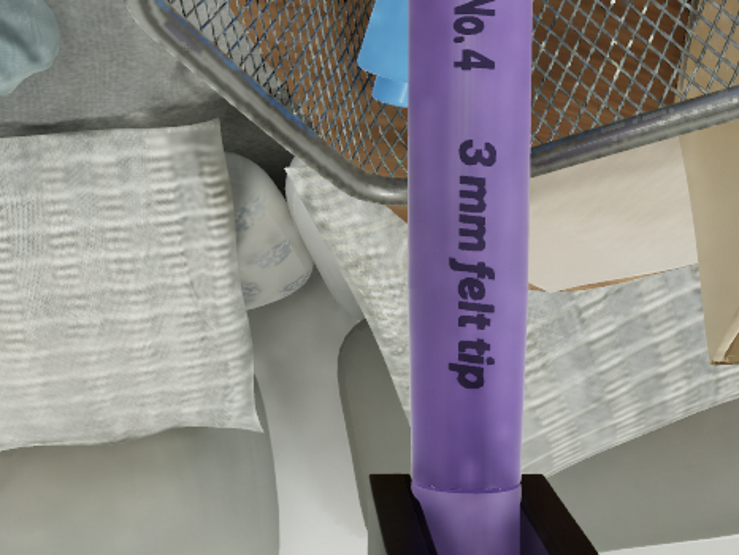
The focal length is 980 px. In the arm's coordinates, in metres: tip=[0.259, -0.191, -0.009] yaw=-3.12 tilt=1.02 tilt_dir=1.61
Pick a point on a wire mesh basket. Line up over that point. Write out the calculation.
Wire mesh basket: at (230, 88)
Where the gripper would land: (413, 84)
Error right in the image ≈ -0.034 m
Error up in the image ≈ 0.026 m
Image right, in the arm's axes = (cos(yaw), sin(yaw)) = (cos(-3.12), sin(-3.12)) = (-1.000, -0.022)
Image up, in the arm's axes = (-sin(yaw), cos(yaw)) = (0.022, -1.000)
Move = error right × image right + error up × image up = -0.034 × (-1.000, -0.022) + 0.026 × (0.022, -1.000) = (0.035, -0.025) m
Target = tip + move = (0.259, -0.191) + (0.035, -0.025) = (0.294, -0.216) m
Length of the move = √(0.035² + (-0.025)²) = 0.043 m
Lined up to begin with (within 0.02 m)? 0.043 ≥ 0.02, so no
